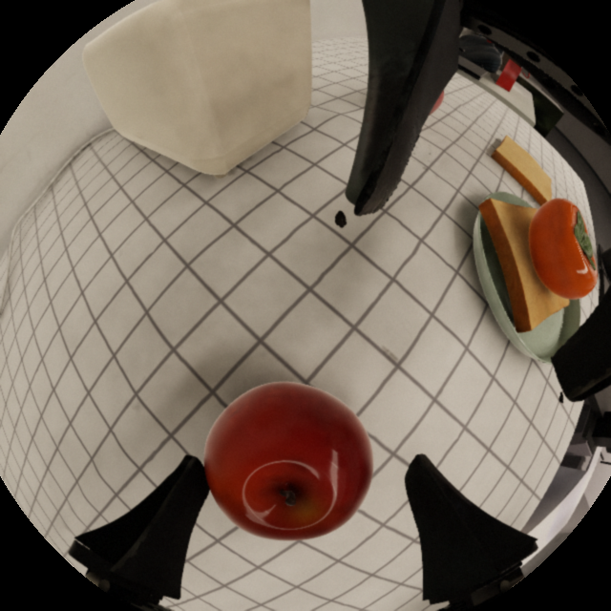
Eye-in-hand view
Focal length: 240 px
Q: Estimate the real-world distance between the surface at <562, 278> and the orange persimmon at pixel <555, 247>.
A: 24mm.
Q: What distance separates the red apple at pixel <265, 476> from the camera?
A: 67mm.
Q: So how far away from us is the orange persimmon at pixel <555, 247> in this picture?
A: 106mm.
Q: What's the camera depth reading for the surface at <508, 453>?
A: 128mm.
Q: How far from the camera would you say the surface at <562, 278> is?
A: 106mm.
